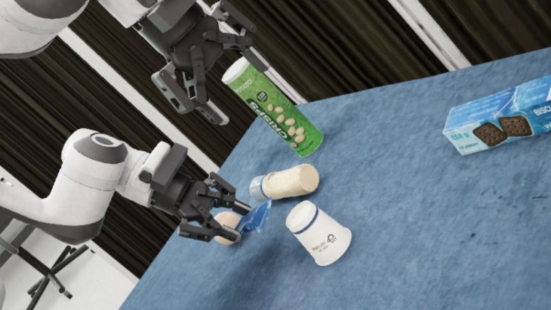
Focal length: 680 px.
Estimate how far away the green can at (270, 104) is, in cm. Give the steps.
Actual size ≈ 22.4 cm
Edges: (241, 74), (316, 150)
Size in pixels = √((316 − 241)² + (150 − 74)²) = 107 px
Depth = focal length × actual size ÷ size in pixels = 680 × 22.4 ÷ 107 = 142.4 cm
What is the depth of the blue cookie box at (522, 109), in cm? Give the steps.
Actual size ≈ 7.3 cm
Edges: (516, 86), (530, 136)
Size in pixels = √((530 − 516)² + (136 − 86)²) = 52 px
Depth = focal length × actual size ÷ size in pixels = 680 × 7.3 ÷ 52 = 95.5 cm
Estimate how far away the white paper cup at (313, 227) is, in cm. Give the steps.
Actual size ≈ 10.7 cm
Edges: (293, 207), (342, 255)
Size in pixels = √((342 − 293)² + (255 − 207)²) = 69 px
Depth = focal length × actual size ÷ size in pixels = 680 × 10.7 ÷ 69 = 105.4 cm
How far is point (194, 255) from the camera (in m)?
1.45
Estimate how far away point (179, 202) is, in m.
1.20
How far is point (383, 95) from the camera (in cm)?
136.7
